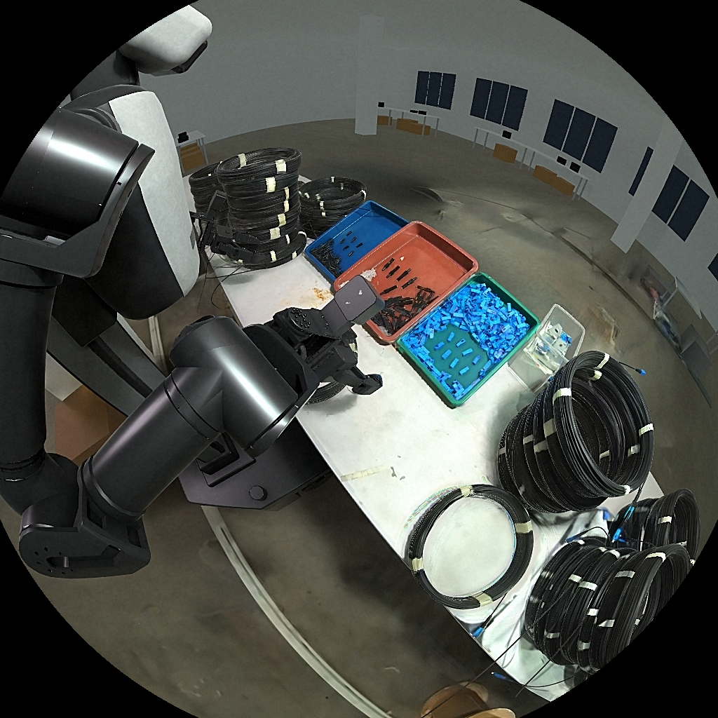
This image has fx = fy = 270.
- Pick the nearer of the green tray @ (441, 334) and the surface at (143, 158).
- The surface at (143, 158)
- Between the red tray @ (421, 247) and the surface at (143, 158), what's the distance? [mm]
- 787 mm
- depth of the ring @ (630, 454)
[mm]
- 314 mm
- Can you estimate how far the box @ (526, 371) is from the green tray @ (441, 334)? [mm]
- 254 mm
